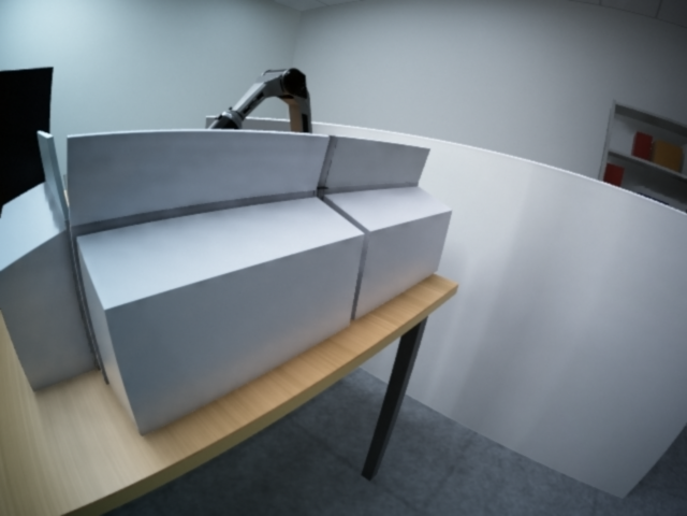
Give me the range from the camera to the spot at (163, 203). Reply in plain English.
Maybe 0.320 m.
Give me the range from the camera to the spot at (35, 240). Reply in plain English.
Maybe 0.256 m.
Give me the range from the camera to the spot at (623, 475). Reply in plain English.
Maybe 0.802 m.
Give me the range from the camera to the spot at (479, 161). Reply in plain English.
Maybe 1.020 m.
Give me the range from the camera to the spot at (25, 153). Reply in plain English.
Maybe 0.479 m.
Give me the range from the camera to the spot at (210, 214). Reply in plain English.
Maybe 0.368 m.
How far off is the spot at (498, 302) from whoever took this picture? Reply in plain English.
Estimated at 1.072 m.
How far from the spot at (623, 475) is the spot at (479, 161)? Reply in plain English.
Estimated: 1.300 m.
